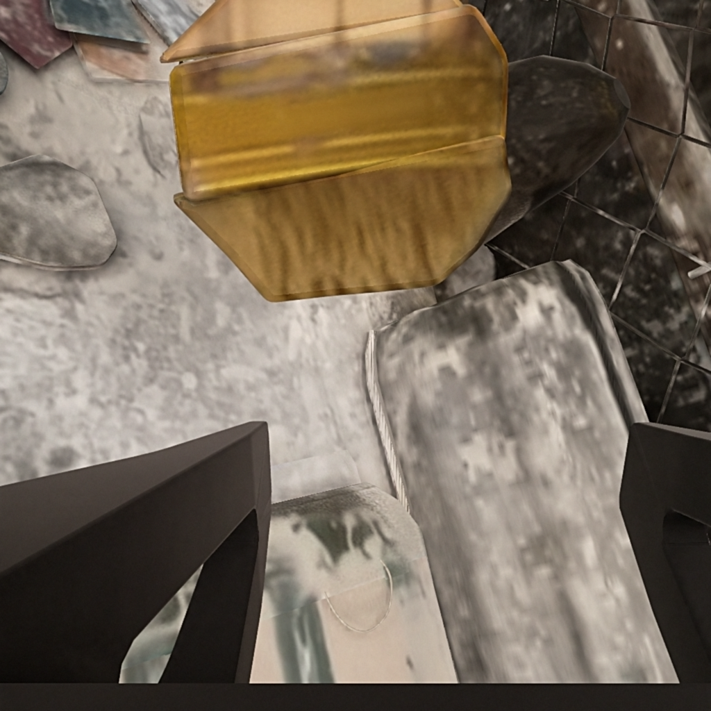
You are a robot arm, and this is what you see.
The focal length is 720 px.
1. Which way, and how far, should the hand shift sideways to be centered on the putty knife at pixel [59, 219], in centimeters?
15.5 cm to the left, roughly.
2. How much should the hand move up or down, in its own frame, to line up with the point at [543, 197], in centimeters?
It's 2.4 cm down in the gripper's frame.
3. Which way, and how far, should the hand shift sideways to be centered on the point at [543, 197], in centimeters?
10.9 cm to the right, roughly.
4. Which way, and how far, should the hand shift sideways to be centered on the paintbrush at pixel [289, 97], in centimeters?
3.2 cm to the left, roughly.
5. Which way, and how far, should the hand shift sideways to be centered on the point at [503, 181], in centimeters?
3.1 cm to the right, roughly.
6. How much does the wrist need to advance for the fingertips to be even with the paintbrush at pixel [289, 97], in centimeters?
The paintbrush at pixel [289, 97] is 11.8 cm ahead.
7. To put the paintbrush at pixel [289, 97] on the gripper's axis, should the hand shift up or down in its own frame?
Move up.
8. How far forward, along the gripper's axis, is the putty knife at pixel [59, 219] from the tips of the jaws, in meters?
0.250 m ahead.
